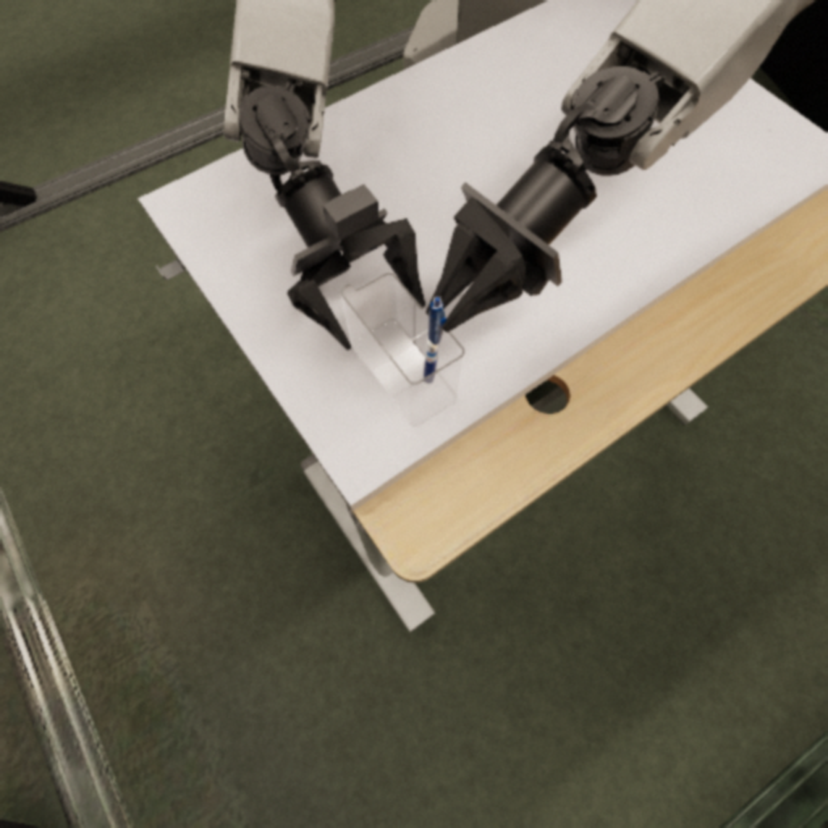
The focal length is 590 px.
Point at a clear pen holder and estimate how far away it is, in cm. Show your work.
Location: (400, 337)
Endpoints: (362, 286), (451, 405)
Apparent span = √((451 - 362)² + (405 - 286)²) = 149 px
True span ≈ 15.2 cm
Distance = focal length · true span / apparent span = 590 · 15.2 / 149 = 60.2 cm
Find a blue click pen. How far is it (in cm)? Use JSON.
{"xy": [434, 333], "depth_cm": 53.1}
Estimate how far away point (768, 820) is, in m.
1.006
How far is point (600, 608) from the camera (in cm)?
116.8
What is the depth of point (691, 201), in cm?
74.9
